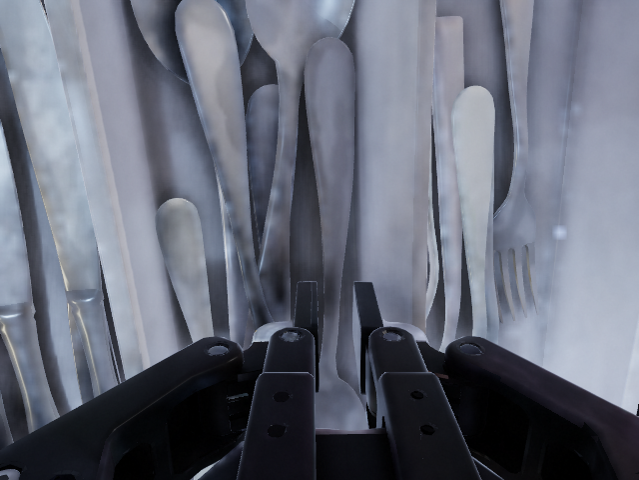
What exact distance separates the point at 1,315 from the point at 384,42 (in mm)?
155

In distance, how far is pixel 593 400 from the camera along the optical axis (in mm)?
89

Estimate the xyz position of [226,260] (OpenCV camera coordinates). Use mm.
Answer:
(-35, 8, 163)

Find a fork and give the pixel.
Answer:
[510,226]

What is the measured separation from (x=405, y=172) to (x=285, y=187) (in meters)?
0.04

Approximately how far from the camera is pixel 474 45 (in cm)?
16.7

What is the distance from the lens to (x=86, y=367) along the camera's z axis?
0.550ft

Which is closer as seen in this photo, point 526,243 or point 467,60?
point 467,60

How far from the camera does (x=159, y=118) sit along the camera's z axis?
0.15m

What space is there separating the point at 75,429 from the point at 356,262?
119 mm

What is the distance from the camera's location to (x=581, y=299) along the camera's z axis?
19.2 centimetres

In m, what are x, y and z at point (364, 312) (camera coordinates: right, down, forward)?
(0.014, 0.022, 0.132)

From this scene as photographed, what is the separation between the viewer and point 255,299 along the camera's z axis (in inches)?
6.38

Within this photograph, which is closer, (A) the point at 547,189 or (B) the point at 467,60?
(B) the point at 467,60

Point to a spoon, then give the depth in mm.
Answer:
(327, 156), 154 mm

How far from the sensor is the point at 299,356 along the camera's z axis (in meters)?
0.10

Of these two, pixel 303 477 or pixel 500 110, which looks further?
pixel 500 110

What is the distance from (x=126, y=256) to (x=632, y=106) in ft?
0.59

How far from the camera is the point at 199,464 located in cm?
10.4
